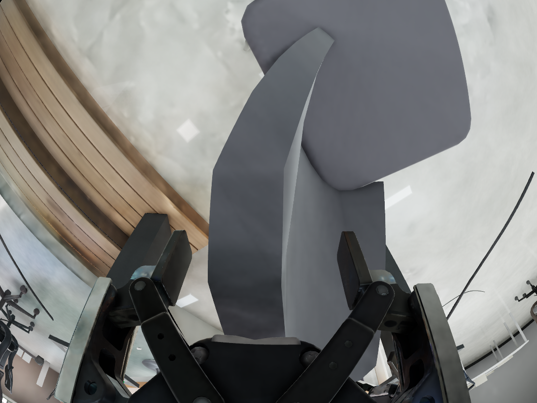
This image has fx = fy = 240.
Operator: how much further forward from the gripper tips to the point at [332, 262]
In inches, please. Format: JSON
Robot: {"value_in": 4.4}
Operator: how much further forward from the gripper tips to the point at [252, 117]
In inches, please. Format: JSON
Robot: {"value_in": 0.8}
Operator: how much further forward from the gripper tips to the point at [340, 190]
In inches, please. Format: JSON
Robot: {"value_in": 12.1}
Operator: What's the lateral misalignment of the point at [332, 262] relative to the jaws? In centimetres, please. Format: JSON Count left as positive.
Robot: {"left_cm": -8.4}
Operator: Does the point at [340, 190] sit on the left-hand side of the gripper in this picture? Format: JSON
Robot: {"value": false}
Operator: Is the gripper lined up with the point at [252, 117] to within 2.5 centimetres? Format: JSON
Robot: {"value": false}
